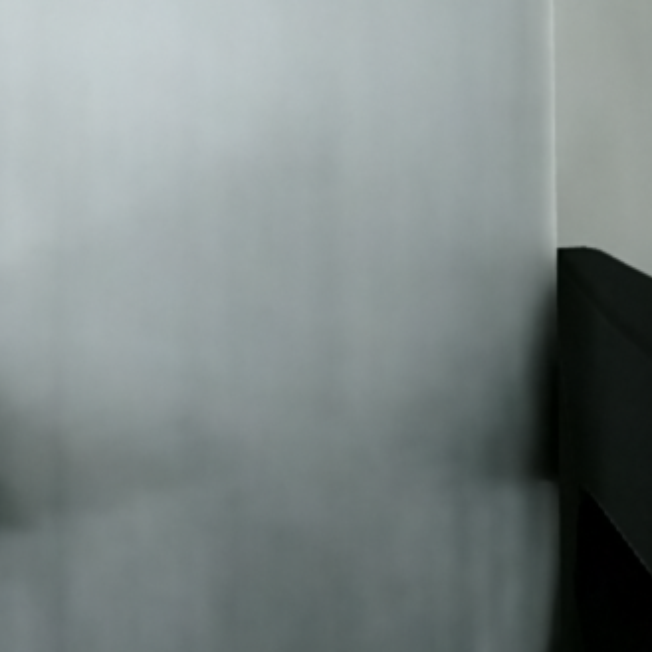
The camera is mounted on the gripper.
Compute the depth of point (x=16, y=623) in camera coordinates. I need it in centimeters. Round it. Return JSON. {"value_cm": 8}
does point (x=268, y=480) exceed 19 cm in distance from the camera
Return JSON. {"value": false}
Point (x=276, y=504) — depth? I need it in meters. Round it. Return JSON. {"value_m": 0.08}
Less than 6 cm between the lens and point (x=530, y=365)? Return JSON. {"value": false}
